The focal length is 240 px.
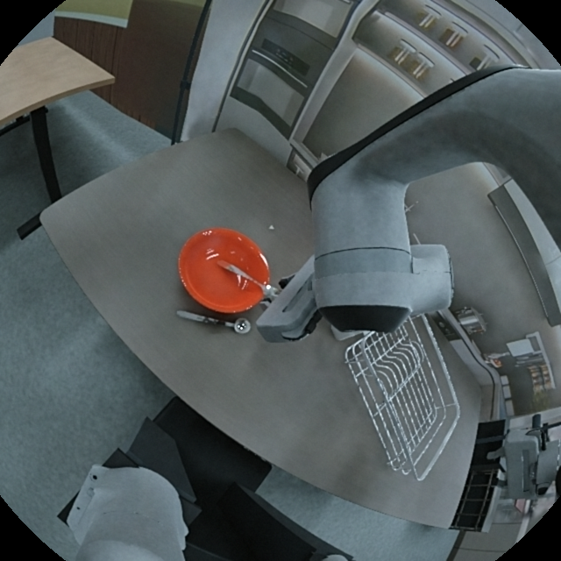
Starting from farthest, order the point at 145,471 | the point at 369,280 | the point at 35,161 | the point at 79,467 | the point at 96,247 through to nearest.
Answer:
the point at 35,161 → the point at 79,467 → the point at 96,247 → the point at 145,471 → the point at 369,280

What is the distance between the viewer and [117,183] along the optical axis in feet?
1.473

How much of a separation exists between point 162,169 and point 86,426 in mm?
1064

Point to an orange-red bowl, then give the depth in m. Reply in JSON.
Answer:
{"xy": [211, 247], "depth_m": 0.470}

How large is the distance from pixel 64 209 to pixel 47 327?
32.19 inches

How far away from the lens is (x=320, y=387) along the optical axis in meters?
0.475

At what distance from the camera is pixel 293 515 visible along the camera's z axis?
860 mm

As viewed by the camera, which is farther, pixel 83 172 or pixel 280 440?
pixel 83 172

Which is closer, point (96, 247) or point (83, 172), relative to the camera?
point (96, 247)

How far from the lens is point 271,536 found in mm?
386

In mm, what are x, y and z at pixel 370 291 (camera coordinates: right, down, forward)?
(69, 8, 178)

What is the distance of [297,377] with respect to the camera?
0.463m

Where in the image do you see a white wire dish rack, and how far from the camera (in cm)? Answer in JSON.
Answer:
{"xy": [409, 462], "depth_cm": 37.6}

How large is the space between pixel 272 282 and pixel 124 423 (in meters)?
0.926

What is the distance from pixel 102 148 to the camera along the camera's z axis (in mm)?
1256

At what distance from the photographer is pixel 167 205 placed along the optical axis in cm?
49.2

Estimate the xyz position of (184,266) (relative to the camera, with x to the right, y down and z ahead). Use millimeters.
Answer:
(-166, -23, 398)

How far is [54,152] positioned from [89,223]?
162.3 centimetres

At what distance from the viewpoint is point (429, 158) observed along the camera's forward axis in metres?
0.133

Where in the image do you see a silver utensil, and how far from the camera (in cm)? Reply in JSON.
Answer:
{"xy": [268, 293], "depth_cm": 44.5}

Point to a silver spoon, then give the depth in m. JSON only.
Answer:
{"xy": [241, 326], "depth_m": 0.455}
